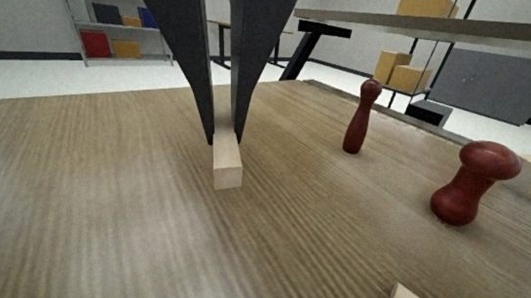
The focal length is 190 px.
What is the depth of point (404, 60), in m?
1.601
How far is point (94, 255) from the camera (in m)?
0.088
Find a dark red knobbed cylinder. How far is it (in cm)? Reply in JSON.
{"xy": [449, 201], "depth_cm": 12.8}
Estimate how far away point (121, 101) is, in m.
0.224
